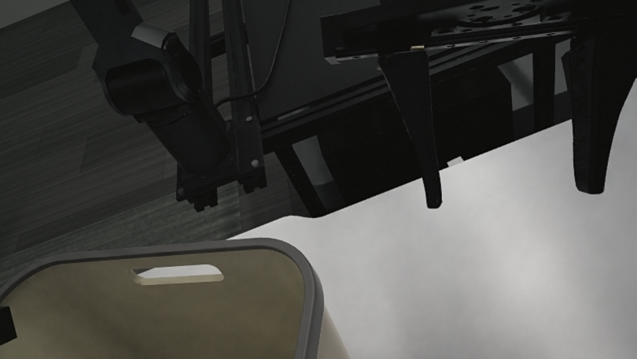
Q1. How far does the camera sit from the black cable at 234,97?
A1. ~76.1 cm

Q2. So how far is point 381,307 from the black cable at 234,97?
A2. ~41.2 cm

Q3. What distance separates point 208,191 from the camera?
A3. ~66.6 cm

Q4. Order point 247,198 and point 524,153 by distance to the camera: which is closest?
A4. point 524,153

